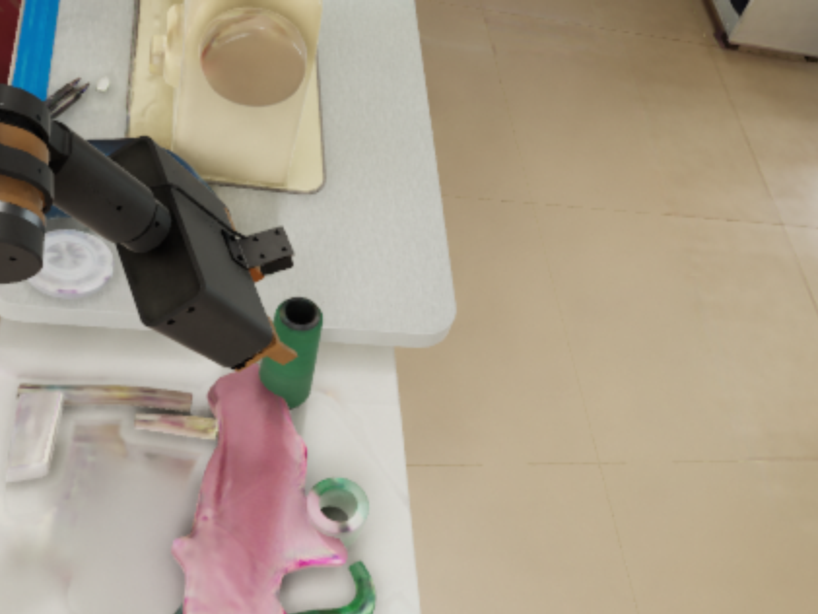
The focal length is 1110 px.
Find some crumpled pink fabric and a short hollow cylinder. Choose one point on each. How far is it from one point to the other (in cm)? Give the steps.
Crumpled pink fabric: pixel (226, 593), depth ~ 81.6 cm
Short hollow cylinder: pixel (346, 529), depth ~ 87.2 cm
Gap in the image plane ~ 8.7 cm
Depth gap = 87.2 - 81.6 = 5.6 cm
Total distance = sqrt(gap in the image plane**2 + depth gap**2) = sqrt(8.7**2 + 5.6**2) = 10.3 cm
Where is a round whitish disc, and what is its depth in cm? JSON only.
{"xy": [82, 269], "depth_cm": 90.9}
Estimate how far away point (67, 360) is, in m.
0.911
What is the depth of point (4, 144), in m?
0.575
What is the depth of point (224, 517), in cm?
85.0
